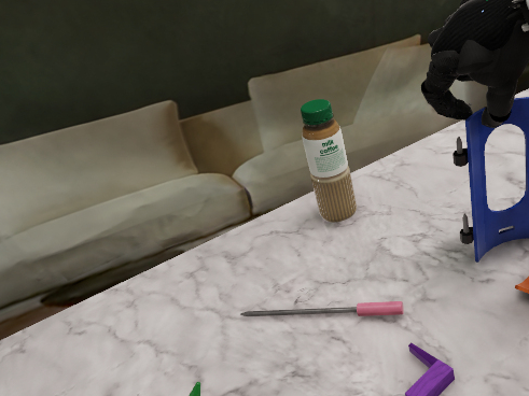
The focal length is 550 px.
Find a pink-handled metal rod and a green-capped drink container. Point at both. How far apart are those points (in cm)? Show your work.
Pink-handled metal rod: at (392, 307), depth ≈ 59.1 cm
Green-capped drink container: at (316, 135), depth ≈ 69.6 cm
Gap across the image ≈ 20.8 cm
Depth gap = 69.6 − 59.1 = 10.5 cm
Straight-line distance = √(gap across the image² + depth gap²) = √(20.8² + 10.5²) = 23.3 cm
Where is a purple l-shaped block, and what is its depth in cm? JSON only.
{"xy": [440, 379], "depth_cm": 50.2}
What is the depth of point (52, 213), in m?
0.88
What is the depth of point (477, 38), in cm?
48.5
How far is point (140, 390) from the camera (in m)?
0.57
